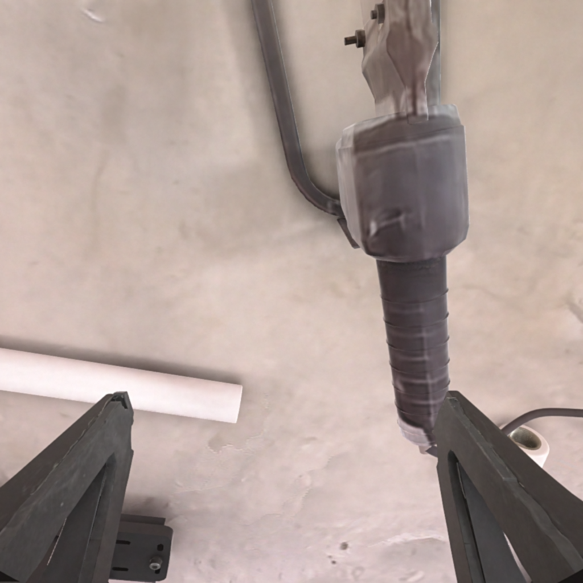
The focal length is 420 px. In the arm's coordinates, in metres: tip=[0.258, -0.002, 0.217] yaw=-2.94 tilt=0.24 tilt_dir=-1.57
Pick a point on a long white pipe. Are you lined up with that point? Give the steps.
Long white pipe: at (88, 380)
Where the gripper would land: (274, 209)
Offset right in the picture: about -0.147 m
Offset up in the picture: about -0.124 m
Picture right, in the arm's axes = (cos(yaw), sin(yaw)) = (cos(-2.94), sin(-2.94)) = (-0.980, -0.200)
Picture up, in the arm's axes = (-sin(yaw), cos(yaw)) = (0.200, -0.980)
Move = offset right * picture right + offset up * picture up = -0.147 * (-0.980, -0.200) + (-0.124) * (0.200, -0.980) = (0.119, 0.151) m
Goal = tip + move = (0.258, -0.002) + (0.119, 0.151) = (0.377, 0.149) m
Length of the move = sqrt(0.119^2 + 0.151^2) = 0.192 m
Lined up (within 0.02 m)? 0.192 >= 0.02, so no
